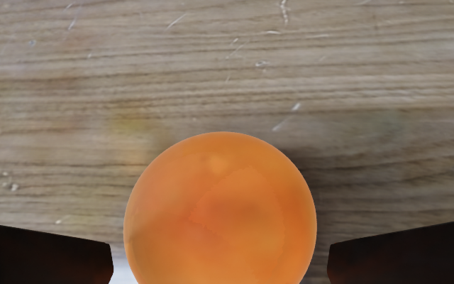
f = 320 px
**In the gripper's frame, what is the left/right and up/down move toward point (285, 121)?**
right 37mm, up 18mm

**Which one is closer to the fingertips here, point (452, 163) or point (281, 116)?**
point (281, 116)

